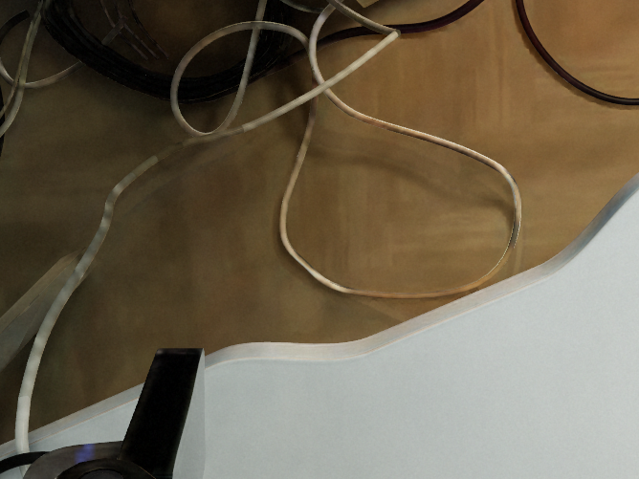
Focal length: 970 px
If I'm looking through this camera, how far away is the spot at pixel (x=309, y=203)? Looking through the camera, the spot at pixel (x=309, y=203) is about 4.3 feet away.
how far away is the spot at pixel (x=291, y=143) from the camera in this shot Looking through the camera, the spot at pixel (x=291, y=143) is about 4.2 feet away.
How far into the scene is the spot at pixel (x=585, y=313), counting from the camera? The camera sees the spot at pixel (x=585, y=313) at a depth of 1.7 feet.
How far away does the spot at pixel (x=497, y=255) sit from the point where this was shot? From where the picture was taken, the spot at pixel (x=497, y=255) is about 4.3 feet away.
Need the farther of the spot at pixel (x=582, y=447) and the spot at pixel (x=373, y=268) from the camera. Of the spot at pixel (x=582, y=447) and the spot at pixel (x=373, y=268), the camera is farther from the spot at pixel (x=373, y=268).
